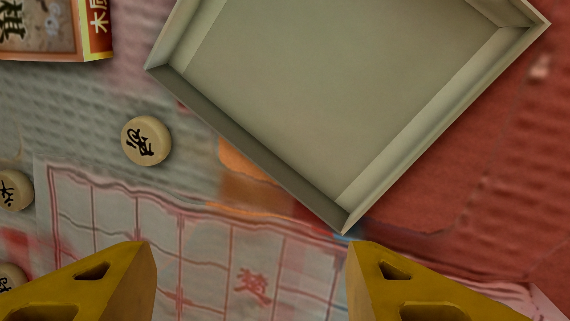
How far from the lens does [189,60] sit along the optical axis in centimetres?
24.0

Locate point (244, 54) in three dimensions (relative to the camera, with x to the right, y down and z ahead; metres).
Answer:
(-0.019, -0.049, 0.230)

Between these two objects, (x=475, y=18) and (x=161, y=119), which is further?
(x=161, y=119)

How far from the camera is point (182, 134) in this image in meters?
0.259

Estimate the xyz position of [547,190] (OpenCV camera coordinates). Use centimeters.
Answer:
(11.0, 1.3, 20.6)

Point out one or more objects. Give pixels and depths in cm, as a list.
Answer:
- black elephant (141, 132): 25.4 cm

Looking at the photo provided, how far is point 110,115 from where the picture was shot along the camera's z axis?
271 millimetres

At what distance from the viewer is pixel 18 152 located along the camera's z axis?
11.98 inches

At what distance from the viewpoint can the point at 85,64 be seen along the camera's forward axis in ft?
0.870

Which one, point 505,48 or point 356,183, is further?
point 356,183

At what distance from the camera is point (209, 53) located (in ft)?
0.772

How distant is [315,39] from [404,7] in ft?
0.131

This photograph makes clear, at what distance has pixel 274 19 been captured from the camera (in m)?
0.219

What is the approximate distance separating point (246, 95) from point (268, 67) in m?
0.018

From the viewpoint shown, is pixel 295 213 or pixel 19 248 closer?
pixel 295 213

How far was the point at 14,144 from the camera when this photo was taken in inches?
11.94

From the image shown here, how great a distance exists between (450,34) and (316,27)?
56mm
